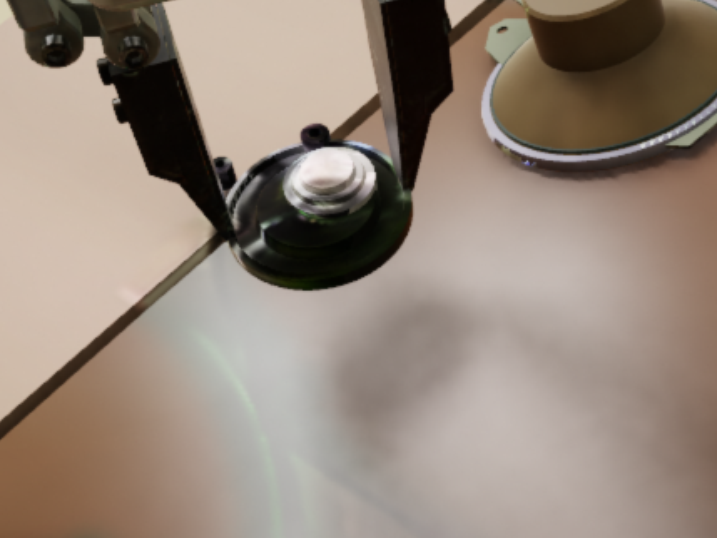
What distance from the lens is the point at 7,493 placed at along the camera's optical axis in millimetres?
288

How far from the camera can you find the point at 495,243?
0.29m

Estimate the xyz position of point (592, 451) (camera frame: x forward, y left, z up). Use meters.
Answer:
(0.233, -0.046, -0.036)

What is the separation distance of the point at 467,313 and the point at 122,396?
0.09 metres

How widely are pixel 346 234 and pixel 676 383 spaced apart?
0.08 meters

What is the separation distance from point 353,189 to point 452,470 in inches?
2.58

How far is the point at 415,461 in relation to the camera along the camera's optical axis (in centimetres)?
24.8

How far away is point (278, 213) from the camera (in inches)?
10.47

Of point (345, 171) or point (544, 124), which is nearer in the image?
point (345, 171)

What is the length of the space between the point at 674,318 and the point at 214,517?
10.8cm

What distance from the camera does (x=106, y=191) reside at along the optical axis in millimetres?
373

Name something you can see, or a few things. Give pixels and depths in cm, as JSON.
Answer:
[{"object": "small tweeter", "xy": [336, 239], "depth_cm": 25.9}, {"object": "small round speaker", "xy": [580, 107], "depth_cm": 29.3}]

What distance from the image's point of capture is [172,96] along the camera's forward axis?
225mm

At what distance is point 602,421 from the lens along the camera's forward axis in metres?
0.24

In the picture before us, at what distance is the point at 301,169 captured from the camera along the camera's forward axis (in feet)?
0.87

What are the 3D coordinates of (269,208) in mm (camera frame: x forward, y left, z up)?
(267, 20, 14)

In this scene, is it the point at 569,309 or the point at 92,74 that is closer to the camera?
the point at 569,309

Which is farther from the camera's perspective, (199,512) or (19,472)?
(19,472)
